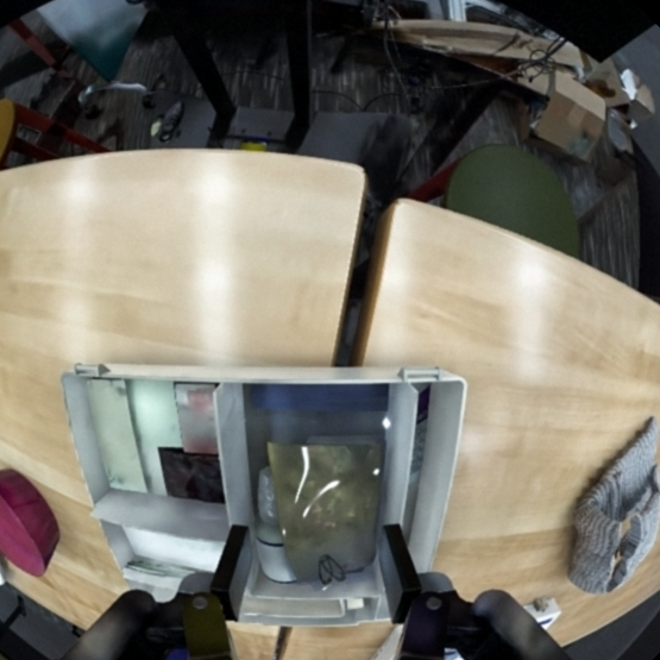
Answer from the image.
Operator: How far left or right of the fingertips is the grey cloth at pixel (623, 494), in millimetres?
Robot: 299 millimetres right
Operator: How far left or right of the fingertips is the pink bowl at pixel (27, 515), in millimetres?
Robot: 253 millimetres left
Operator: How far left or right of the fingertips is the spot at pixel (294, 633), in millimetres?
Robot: 22 millimetres left
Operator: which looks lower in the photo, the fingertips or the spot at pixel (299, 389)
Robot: the fingertips
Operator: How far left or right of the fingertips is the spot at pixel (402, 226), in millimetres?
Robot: 51 millimetres right
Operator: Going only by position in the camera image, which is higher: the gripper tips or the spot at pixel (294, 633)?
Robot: the gripper tips
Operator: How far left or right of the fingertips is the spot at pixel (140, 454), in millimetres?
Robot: 115 millimetres left
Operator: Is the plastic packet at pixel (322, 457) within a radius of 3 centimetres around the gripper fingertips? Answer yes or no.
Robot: no
